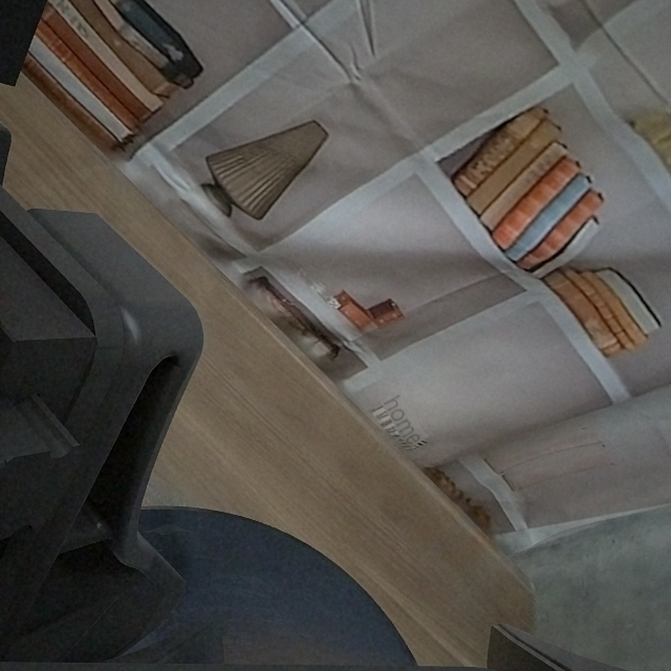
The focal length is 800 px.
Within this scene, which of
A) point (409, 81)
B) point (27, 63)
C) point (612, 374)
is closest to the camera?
point (409, 81)

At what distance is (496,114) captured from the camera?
0.688 m

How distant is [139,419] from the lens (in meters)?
0.083

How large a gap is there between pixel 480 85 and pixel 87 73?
35.4 cm

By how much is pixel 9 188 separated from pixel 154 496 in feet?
0.925

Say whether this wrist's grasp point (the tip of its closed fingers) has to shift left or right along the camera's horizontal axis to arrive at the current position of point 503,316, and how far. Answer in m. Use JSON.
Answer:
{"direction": "right", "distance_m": 0.171}

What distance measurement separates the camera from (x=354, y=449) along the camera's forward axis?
0.865 meters

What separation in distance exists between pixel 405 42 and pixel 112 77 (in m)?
0.268

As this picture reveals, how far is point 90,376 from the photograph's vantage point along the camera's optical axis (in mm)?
67

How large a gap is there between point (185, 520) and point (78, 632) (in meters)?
0.025

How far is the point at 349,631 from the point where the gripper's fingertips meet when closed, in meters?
0.014

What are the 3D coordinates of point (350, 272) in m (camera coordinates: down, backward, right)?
(-0.065, -0.818, 0.016)

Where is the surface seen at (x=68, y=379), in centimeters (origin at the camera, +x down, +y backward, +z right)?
(0.4, -6.6, -2.2)

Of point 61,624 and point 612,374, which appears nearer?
point 61,624

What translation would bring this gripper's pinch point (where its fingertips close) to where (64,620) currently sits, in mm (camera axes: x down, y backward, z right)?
(-11, 21, -49)

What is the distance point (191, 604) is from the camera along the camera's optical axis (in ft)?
0.650

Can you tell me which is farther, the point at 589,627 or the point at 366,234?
the point at 589,627

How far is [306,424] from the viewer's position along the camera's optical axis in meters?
0.823

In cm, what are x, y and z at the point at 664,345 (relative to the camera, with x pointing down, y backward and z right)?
(1.0, -80.6, 33.2)

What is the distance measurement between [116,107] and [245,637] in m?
0.620

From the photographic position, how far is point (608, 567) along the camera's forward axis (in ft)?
3.221

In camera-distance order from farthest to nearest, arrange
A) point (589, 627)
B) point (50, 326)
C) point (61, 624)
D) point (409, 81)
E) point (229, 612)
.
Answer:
point (589, 627), point (409, 81), point (229, 612), point (61, 624), point (50, 326)

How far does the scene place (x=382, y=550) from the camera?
2.721ft

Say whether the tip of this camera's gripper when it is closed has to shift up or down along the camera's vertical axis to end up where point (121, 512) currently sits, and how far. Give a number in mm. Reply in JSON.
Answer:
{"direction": "up", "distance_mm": 38}

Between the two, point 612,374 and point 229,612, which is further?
point 612,374

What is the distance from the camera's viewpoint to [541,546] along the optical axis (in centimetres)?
108.4

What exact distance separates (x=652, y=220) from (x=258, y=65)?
374 mm
